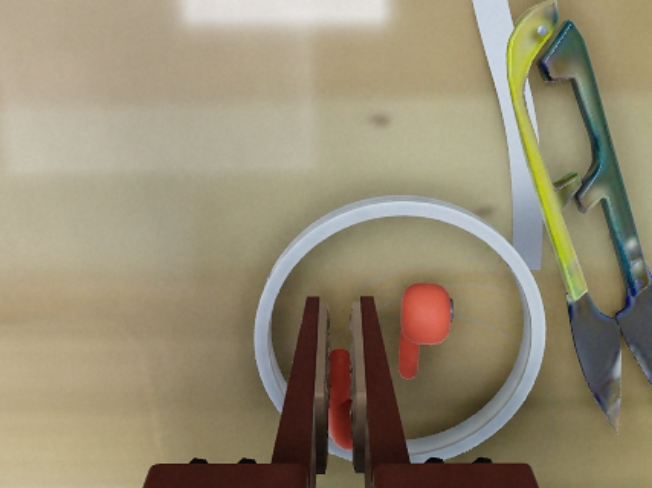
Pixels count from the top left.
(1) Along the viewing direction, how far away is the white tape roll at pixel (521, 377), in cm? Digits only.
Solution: 18.6
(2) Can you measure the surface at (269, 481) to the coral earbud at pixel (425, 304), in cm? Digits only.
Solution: 8.6
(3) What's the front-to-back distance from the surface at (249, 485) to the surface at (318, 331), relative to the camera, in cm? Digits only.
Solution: 5.3
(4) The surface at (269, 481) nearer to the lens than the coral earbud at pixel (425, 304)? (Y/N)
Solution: Y
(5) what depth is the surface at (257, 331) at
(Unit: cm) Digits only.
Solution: 18.2
